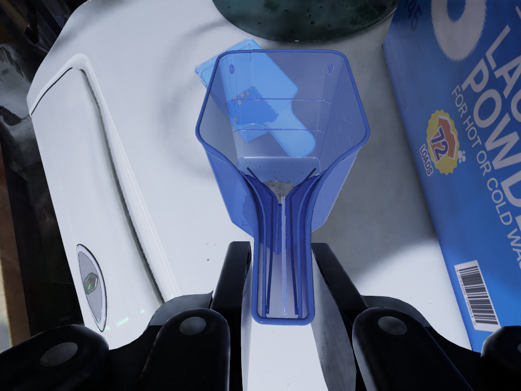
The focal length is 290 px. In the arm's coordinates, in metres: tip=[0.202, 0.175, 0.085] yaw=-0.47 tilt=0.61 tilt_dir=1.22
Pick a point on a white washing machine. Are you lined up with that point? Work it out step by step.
White washing machine: at (114, 315)
Where the gripper would land if it went straight down: (283, 289)
Gap right in the image ≈ -0.162 m
Gap up in the image ≈ -0.019 m
Image right, in the arm's axes = (cos(yaw), sin(yaw)) = (cos(-0.47), sin(-0.47)) = (0.892, -0.453)
Image up, in the arm's axes = (-sin(yaw), cos(yaw)) = (0.453, 0.892)
Move = gap right × image right + gap up × image up = -0.162 × (0.892, -0.453) + (-0.019) × (0.453, 0.892) = (-0.153, 0.056) m
Goal = tip + move = (0.202, 0.175) + (-0.153, 0.056) = (0.049, 0.231) m
Distance to move = √((-0.153)² + 0.056²) = 0.163 m
Lined up (within 0.02 m)? 0.163 ≥ 0.02, so no
